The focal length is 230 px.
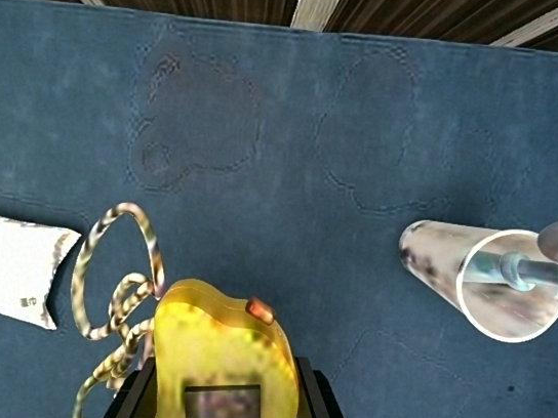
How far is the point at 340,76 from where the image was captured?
23.2 cm

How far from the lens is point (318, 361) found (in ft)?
0.898

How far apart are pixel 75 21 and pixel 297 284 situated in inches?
14.01

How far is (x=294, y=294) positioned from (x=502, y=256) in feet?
0.544

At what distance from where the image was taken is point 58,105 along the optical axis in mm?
185

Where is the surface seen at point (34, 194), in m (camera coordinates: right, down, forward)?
(-0.256, -0.016, 0.194)

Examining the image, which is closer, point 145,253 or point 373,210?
point 145,253

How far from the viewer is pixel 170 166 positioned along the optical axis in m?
0.215

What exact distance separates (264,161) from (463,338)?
0.918 ft

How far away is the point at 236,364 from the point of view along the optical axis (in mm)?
108

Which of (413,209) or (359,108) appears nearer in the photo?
(359,108)

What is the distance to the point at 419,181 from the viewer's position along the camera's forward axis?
0.263 m

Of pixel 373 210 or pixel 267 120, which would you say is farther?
pixel 373 210

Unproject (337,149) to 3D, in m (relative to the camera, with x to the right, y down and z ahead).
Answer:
(0.055, -0.066, 0.243)

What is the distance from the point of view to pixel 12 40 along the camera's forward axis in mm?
167

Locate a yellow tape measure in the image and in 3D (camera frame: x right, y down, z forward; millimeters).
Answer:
(209, 415), at (-33, 87, 107)

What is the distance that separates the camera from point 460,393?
30.5 centimetres

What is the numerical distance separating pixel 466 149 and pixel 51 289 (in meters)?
0.456
